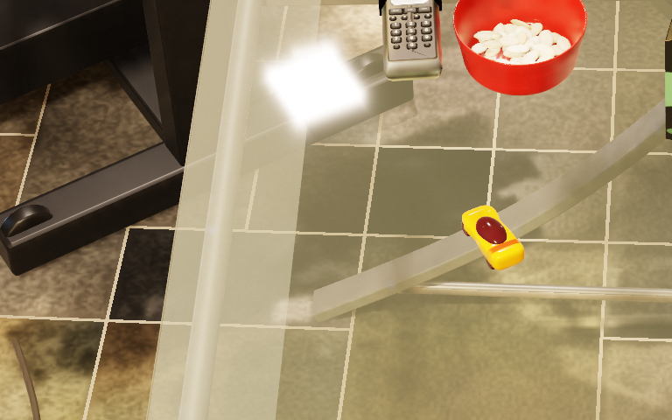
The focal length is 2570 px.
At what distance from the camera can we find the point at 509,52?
2300 mm

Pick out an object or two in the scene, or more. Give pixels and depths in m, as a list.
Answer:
- small toy (496,245): 2.122 m
- red bowl (556,16): 2.314 m
- remote control (423,52): 2.163 m

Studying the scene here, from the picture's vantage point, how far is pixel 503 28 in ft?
7.622

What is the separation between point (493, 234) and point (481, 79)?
0.195 metres

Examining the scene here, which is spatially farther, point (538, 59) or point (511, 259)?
point (538, 59)

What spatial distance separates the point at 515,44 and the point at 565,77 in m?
0.062

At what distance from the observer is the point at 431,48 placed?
216.6 centimetres

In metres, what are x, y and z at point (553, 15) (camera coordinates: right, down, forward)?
(0.196, -0.175, 2.316)

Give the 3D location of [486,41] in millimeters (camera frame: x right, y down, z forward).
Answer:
(136, -151, 2310)

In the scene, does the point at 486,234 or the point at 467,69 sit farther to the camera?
the point at 467,69

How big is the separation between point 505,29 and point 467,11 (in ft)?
0.145

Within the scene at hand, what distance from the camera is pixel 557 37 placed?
91.05 inches

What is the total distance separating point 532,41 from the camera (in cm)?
230.5

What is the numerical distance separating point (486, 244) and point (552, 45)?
0.267 meters

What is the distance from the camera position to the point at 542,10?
7.611 feet

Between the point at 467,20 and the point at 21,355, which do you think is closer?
the point at 467,20

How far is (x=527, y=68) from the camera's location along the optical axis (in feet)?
7.312

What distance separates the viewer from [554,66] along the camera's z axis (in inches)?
88.10
